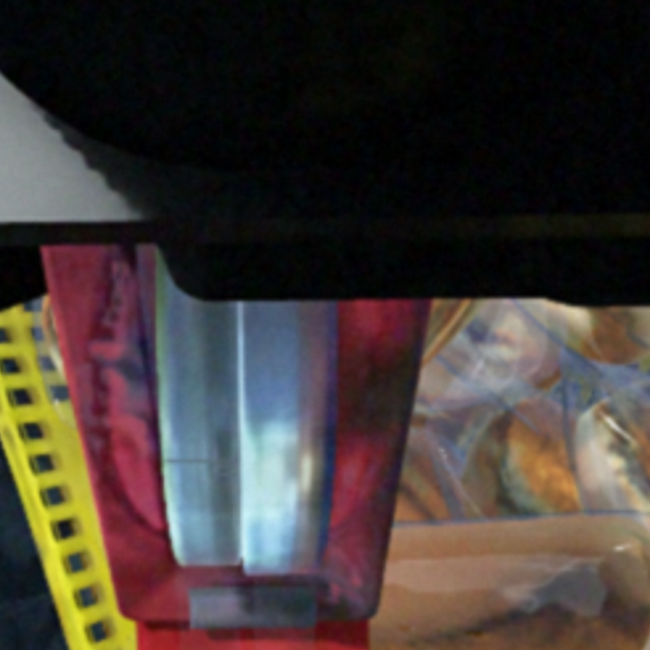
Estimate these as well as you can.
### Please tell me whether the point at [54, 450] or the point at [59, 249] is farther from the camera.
point at [54, 450]

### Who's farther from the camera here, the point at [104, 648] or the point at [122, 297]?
point at [104, 648]

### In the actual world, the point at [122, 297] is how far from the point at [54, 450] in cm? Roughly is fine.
41

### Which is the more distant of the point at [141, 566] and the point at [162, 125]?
point at [141, 566]

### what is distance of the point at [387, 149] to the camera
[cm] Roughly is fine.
6

